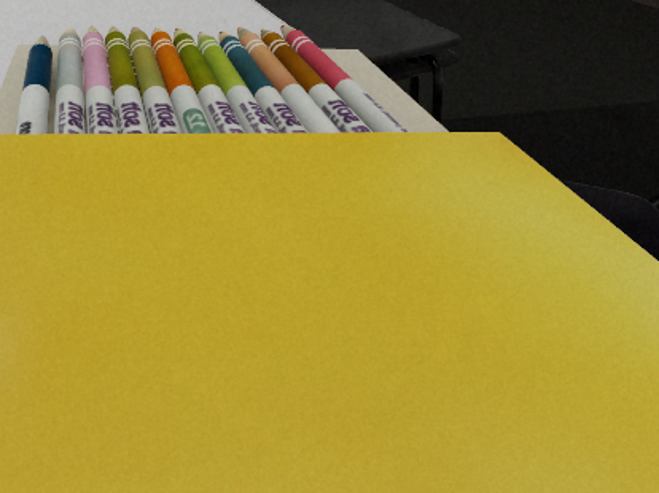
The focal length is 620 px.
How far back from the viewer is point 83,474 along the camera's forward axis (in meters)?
0.066

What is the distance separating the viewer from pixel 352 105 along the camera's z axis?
168 millimetres

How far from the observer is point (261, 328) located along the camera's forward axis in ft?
0.289

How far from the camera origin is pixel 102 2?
238mm

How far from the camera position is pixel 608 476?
82 mm

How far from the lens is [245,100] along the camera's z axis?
0.153 metres

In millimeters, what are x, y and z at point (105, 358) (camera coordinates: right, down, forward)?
(-29, 14, 78)

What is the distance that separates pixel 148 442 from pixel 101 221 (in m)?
0.042

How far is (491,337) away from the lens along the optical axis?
96 millimetres

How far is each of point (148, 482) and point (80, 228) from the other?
0.045 metres

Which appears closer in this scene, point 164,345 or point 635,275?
point 164,345

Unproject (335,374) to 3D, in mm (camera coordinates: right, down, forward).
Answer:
(-1, 15, 85)

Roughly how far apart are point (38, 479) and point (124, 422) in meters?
0.011

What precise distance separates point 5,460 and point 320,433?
3.5cm

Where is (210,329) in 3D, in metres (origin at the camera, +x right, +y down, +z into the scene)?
(-0.017, 0.011, 0.086)

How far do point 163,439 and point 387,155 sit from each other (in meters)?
0.082

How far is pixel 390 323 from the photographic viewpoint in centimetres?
9.4

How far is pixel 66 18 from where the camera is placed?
0.214 m
